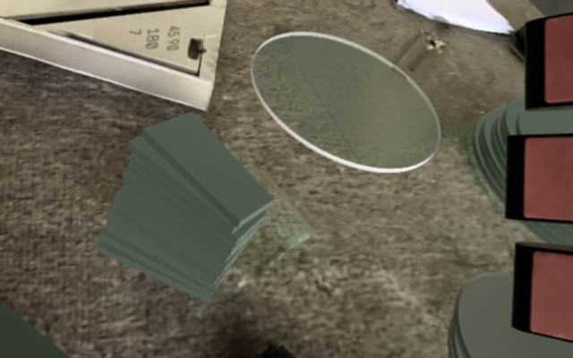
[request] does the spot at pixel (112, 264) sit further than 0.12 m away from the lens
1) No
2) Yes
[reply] 2) Yes
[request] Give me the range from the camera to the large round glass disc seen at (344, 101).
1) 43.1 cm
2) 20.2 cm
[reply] 1) 43.1 cm
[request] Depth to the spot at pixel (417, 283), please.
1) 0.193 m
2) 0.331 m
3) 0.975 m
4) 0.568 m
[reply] 2) 0.331 m
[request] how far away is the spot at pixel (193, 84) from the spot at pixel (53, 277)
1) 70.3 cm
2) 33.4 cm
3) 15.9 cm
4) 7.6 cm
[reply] 3) 15.9 cm
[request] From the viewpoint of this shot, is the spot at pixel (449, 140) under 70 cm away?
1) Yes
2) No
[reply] 1) Yes
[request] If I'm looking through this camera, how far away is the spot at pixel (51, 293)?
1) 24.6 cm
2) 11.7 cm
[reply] 1) 24.6 cm
